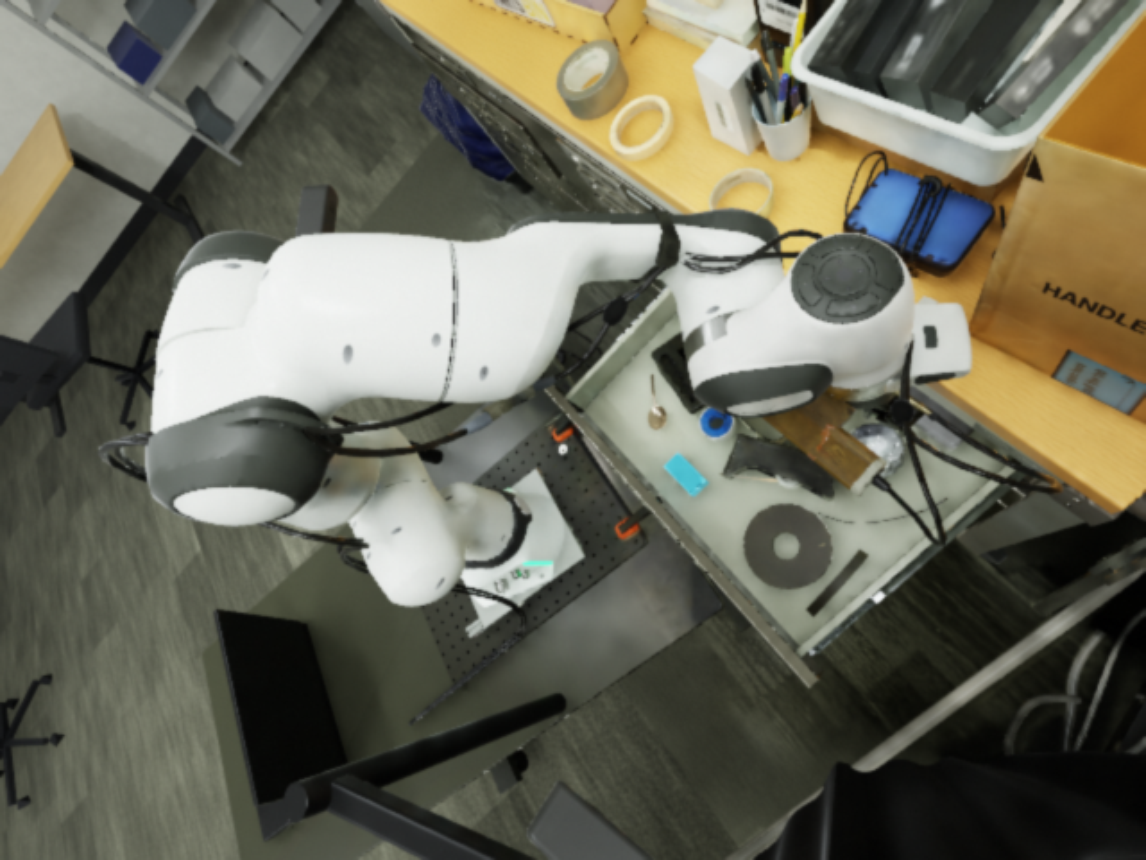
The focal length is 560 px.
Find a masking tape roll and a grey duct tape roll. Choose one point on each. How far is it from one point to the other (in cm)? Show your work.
Masking tape roll: at (636, 108), depth ≈ 88.6 cm
Grey duct tape roll: at (595, 60), depth ≈ 93.0 cm
Offset in the image plane ≈ 12.4 cm
Depth offset = 93.0 − 88.6 = 4.4 cm
Distance = √(offset in the image plane² + depth offset²) = √(12.4² + 4.4²) = 13.2 cm
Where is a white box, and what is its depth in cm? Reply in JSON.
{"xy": [713, 68], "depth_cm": 69.9}
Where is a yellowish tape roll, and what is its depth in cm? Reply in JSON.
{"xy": [758, 174], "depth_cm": 75.2}
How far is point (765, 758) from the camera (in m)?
1.428
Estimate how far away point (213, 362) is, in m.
0.347
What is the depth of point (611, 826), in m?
0.329
